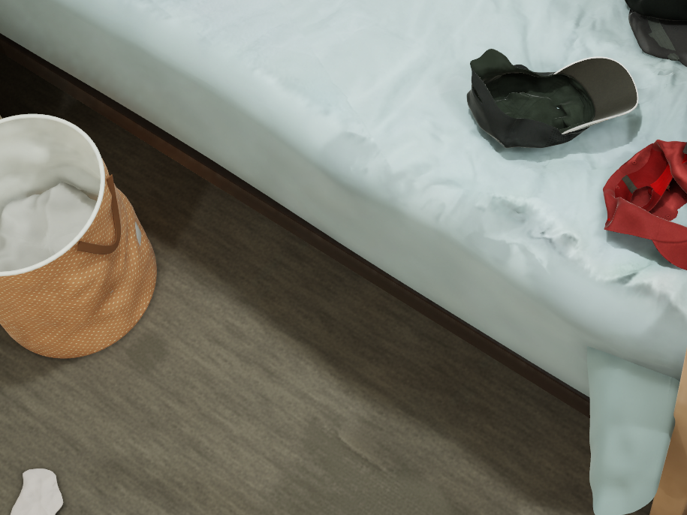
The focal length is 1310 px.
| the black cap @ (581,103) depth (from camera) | 2.2 m |
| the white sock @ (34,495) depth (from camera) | 2.9 m |
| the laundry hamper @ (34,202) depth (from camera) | 3.0 m |
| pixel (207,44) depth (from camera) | 2.4 m |
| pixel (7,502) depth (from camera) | 2.9 m |
